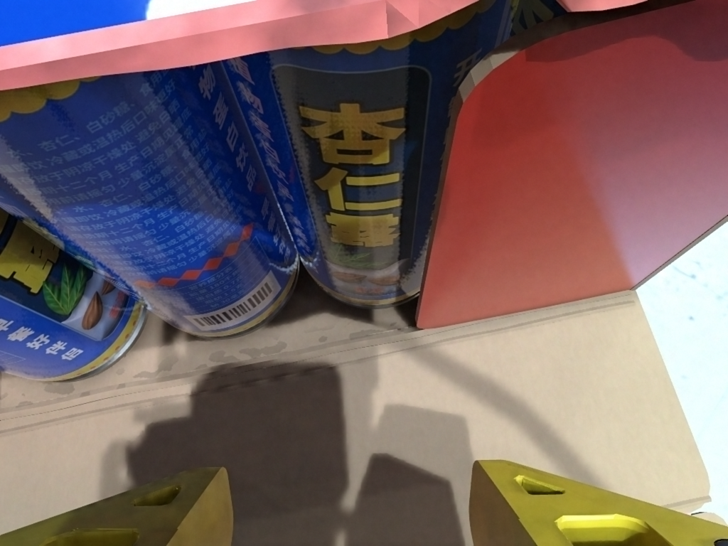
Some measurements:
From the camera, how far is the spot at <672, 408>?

Approximately 16.4 cm

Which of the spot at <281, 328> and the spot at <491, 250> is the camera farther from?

The spot at <281, 328>

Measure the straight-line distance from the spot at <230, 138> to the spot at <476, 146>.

Approximately 5.0 cm

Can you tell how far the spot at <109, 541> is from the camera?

Approximately 6.8 cm

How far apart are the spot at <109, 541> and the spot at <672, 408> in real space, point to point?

Approximately 15.8 cm

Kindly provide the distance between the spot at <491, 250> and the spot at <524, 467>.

Approximately 4.8 cm

